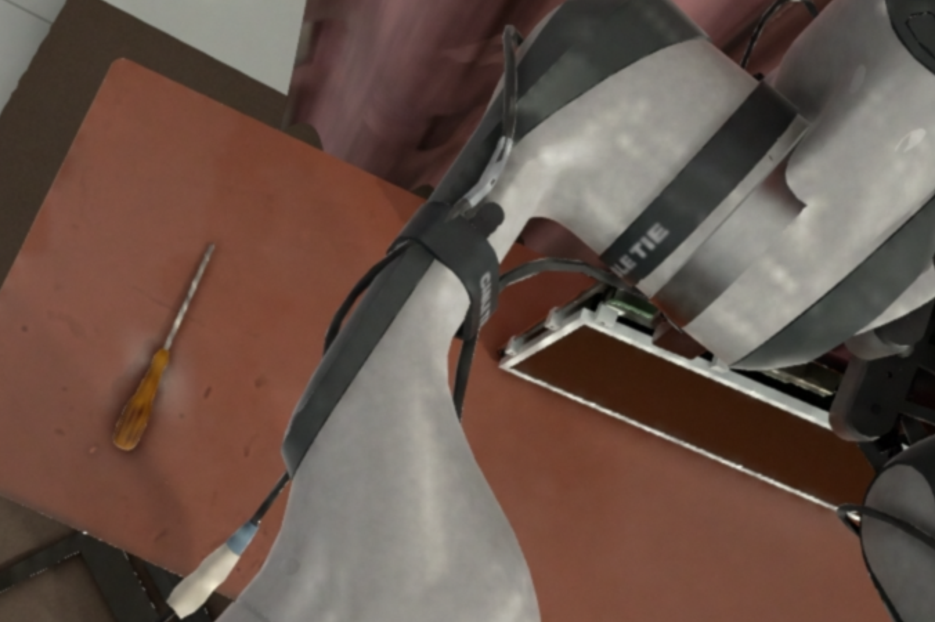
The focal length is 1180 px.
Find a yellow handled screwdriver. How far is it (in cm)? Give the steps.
Position in the image: (122, 433)
Opposite edges: (121, 447), (214, 242)
Size in pixels = √((214 − 121)² + (447 − 242)²) = 225 px
Actual size ≈ 21.8 cm
Depth = focal length × actual size ÷ size in pixels = 1180 × 21.8 ÷ 225 = 114.3 cm
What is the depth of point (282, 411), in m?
1.140
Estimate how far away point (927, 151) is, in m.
0.444
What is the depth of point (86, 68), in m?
1.651
